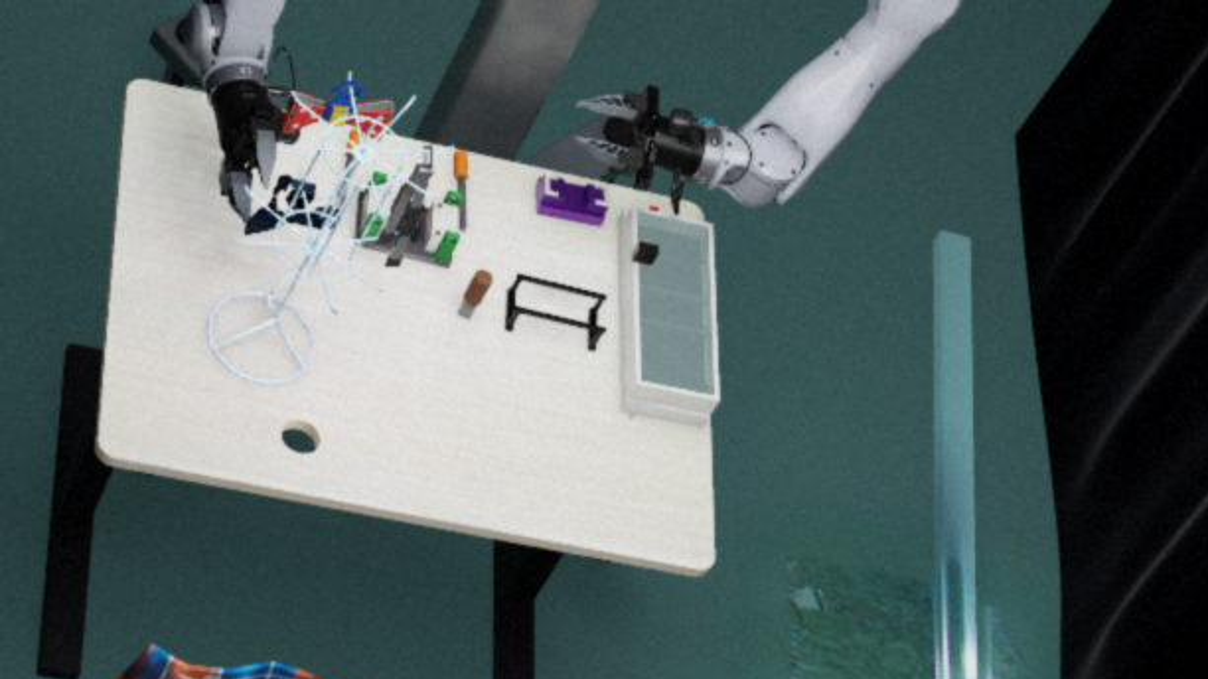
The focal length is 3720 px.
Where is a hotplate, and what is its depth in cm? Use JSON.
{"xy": [681, 364], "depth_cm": 484.1}
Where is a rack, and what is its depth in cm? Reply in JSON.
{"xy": [512, 318], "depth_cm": 482.1}
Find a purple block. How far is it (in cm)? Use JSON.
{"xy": [553, 202], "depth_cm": 496.1}
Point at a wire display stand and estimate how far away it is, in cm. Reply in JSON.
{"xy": [316, 249], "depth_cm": 452.6}
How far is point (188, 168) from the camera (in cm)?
478.5
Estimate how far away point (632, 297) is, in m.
4.880
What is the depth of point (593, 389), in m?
4.839
